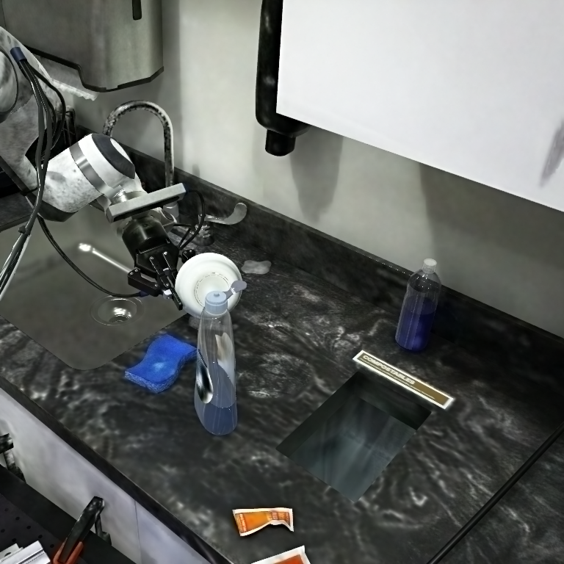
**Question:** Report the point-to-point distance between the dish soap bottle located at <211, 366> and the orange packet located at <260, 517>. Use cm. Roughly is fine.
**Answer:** 21 cm

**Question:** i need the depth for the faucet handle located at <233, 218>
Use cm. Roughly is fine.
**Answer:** 138 cm

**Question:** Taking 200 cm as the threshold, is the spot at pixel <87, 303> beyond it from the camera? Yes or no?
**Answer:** no

